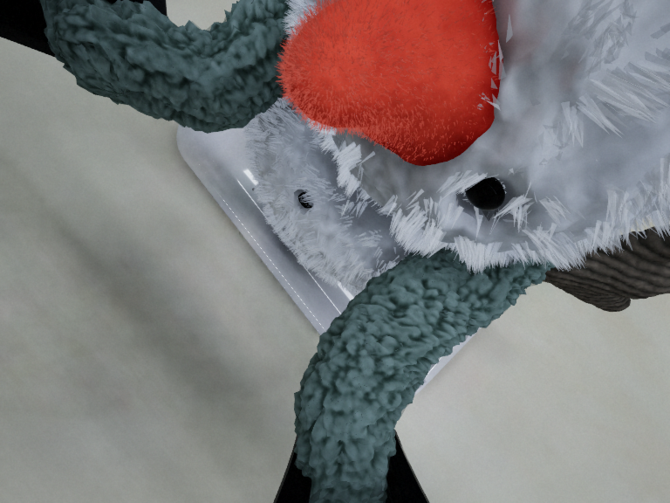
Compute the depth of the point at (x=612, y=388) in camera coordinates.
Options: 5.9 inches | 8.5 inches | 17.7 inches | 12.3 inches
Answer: 8.5 inches
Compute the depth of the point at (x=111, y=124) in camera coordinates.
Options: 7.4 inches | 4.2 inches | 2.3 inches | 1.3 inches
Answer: 7.4 inches
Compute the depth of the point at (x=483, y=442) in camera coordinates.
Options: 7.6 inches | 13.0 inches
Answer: 7.6 inches
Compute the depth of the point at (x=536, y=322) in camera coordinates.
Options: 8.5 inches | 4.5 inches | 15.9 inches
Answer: 8.5 inches
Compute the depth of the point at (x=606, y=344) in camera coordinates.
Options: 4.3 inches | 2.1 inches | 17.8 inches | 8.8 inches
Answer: 8.8 inches
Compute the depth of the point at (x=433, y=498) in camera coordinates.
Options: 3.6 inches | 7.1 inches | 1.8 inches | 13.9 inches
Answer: 7.1 inches
